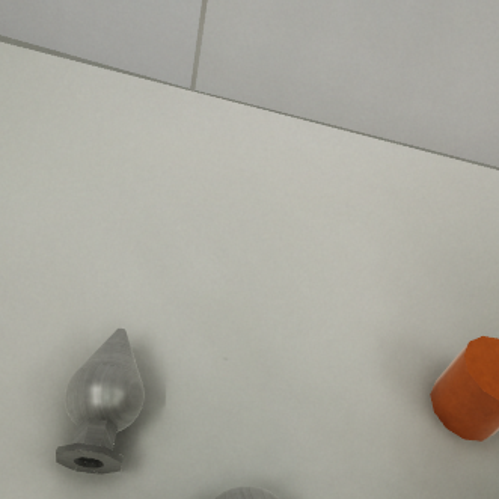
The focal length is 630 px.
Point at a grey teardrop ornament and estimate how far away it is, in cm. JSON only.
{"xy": [113, 406], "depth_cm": 26.1}
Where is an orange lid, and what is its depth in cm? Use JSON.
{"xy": [475, 397], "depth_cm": 32.3}
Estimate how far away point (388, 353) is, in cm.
36.9
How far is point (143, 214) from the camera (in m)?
0.38
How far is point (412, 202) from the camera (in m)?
0.47
